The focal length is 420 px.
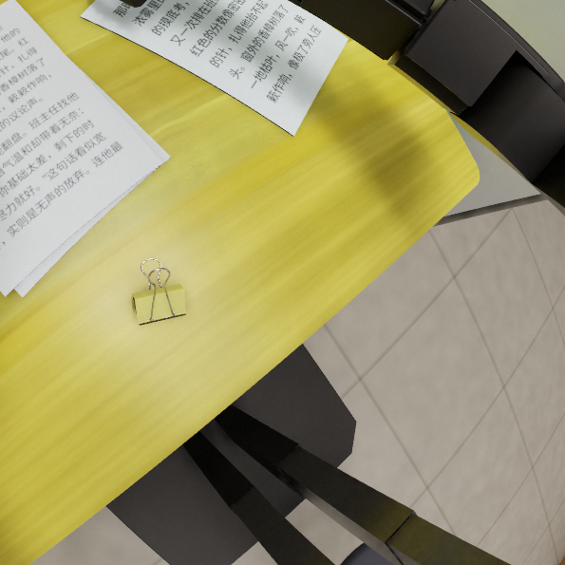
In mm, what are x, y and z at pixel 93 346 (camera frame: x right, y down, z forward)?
(-181, 59, 372)

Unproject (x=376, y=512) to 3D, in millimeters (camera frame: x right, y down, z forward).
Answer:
(106, 242, 397)

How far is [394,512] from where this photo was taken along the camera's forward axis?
38.2 cm

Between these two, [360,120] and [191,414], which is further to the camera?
[360,120]

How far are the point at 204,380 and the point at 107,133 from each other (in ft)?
0.905

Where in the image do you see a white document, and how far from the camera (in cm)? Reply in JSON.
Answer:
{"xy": [36, 274], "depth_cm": 35.3}

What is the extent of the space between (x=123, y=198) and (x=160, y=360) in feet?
0.548

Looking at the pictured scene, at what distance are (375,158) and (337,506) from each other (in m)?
0.438

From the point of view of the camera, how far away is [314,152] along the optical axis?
19.52 inches

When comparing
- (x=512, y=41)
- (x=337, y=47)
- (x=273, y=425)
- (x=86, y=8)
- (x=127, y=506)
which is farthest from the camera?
(x=273, y=425)

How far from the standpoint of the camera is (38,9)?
367 mm

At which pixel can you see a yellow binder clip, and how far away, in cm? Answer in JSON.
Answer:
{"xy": [146, 302], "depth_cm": 38.2}

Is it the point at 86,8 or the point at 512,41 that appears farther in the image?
the point at 86,8

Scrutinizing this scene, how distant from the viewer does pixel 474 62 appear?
1.048 ft

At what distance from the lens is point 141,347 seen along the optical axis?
392 mm

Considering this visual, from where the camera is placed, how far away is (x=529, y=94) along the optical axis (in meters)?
0.320

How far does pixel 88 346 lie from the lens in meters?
0.370

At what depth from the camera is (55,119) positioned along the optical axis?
36.8 cm

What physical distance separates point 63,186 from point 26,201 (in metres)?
0.040
